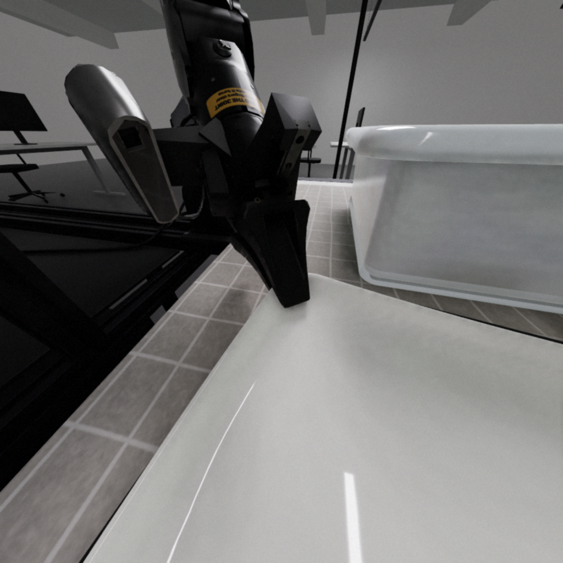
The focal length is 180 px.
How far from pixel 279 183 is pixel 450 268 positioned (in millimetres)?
190

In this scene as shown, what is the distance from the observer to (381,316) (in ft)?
0.445

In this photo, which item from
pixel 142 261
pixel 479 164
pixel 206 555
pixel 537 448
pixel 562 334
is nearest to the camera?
pixel 206 555

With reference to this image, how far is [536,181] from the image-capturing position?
12.4 centimetres

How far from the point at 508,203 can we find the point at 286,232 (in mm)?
168

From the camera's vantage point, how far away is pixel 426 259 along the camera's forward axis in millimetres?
180

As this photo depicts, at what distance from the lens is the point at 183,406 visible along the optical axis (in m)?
0.121

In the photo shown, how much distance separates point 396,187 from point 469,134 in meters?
0.047

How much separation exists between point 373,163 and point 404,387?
0.230 metres

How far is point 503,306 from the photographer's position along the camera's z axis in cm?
19.5

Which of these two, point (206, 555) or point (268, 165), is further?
point (268, 165)

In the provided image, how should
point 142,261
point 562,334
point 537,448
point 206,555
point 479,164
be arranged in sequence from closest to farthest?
point 206,555
point 537,448
point 479,164
point 562,334
point 142,261

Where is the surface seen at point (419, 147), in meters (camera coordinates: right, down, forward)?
(0.085, -0.082, 0.110)

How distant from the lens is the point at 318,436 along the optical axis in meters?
0.088

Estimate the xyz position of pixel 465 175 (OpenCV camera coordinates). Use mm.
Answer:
(133, -77, 130)

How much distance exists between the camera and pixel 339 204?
46.8 centimetres

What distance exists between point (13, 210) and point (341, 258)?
35.40 inches

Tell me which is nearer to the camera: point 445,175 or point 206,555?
point 206,555

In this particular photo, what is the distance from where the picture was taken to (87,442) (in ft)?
0.349

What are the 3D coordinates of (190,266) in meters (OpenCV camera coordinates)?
(-0.182, -0.029, 0.360)

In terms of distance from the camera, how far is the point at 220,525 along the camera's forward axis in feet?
0.226

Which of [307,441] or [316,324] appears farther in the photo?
[316,324]

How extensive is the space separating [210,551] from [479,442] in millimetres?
125
